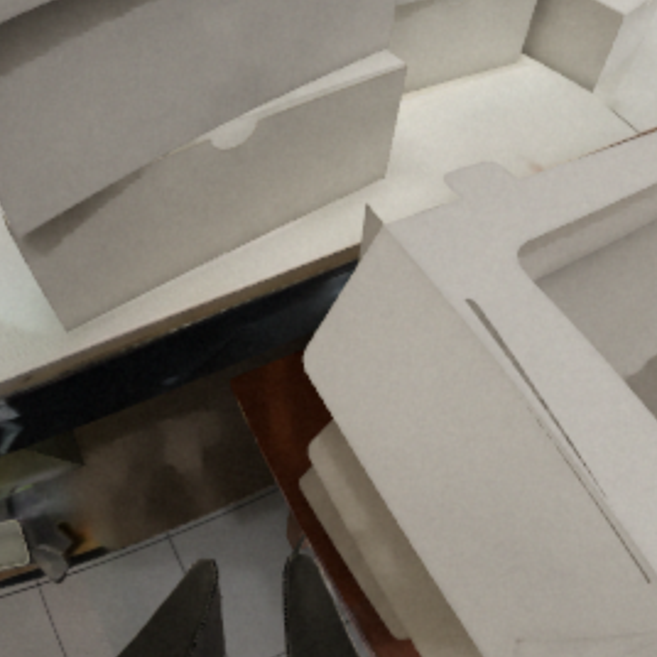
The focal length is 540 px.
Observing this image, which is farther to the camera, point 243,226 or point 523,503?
point 243,226

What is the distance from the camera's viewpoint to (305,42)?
16.2cm

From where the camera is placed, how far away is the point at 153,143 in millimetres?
147

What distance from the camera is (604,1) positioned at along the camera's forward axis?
0.871 feet

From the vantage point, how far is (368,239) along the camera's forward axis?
152 mm

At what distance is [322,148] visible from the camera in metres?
0.20

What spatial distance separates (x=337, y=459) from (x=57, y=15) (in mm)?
189

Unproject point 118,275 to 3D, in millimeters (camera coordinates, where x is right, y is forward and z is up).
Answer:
(-77, 186, 18)

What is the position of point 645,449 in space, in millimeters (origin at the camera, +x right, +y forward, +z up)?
(67, 99, -27)

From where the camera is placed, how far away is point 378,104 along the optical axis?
202 mm

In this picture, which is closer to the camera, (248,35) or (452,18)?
(248,35)

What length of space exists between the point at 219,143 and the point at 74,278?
0.228 ft

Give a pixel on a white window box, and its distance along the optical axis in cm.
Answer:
[574,496], 9.8 cm

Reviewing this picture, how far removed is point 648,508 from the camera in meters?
0.09

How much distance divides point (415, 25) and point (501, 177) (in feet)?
0.47

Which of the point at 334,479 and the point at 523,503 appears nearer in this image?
the point at 523,503

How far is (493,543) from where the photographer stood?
0.365 feet

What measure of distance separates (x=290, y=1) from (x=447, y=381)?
121 millimetres
